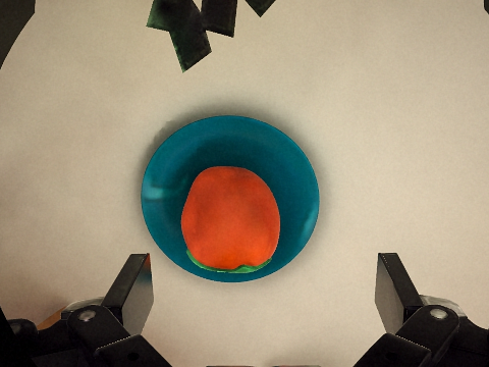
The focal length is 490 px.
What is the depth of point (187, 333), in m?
0.310
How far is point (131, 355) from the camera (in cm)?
11.4
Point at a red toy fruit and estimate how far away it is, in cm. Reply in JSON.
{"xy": [230, 218], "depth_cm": 23.1}
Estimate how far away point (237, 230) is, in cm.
23.1
